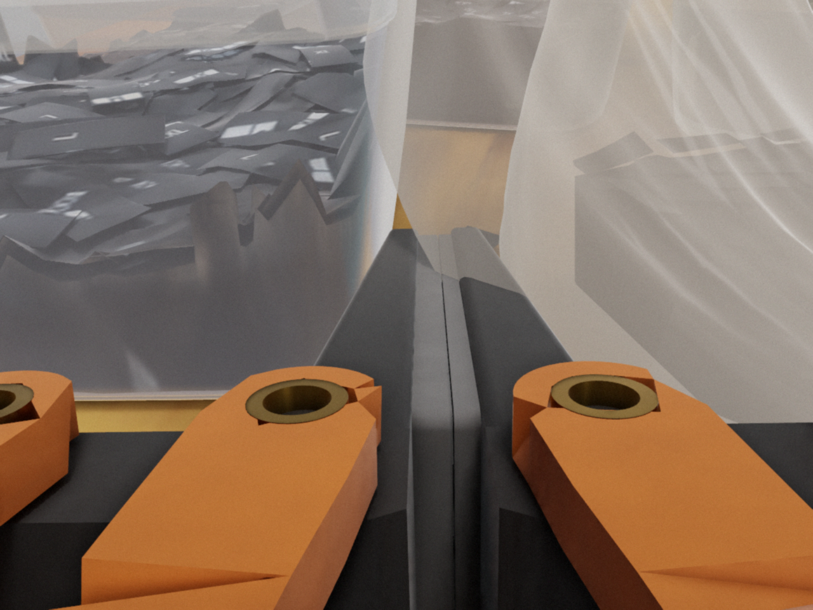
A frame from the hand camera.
You point straight at point [156, 412] after moving five centimetres to the left and three centimetres down.
You point straight at point [88, 424] after moving six centimetres to the left and three centimetres down.
Only counting the approach direction, point [156, 412] is forward of the fingertip plane by one centimetre.
